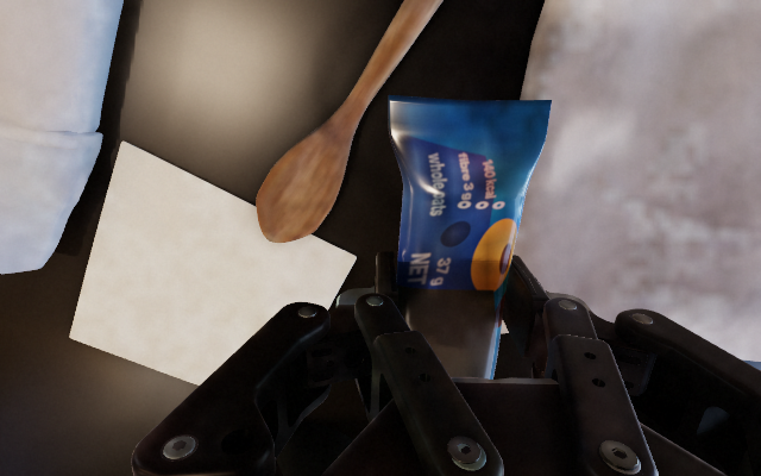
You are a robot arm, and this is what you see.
What is the separation between the fingertips and the wooden spoon at (320,176)?
A) 29.1 cm
B) 13.6 cm
C) 6.4 cm
D) 62.0 cm
B)
the white napkin at (156,308) less than 50 cm from the end effector fingertips
A) No
B) Yes
B)
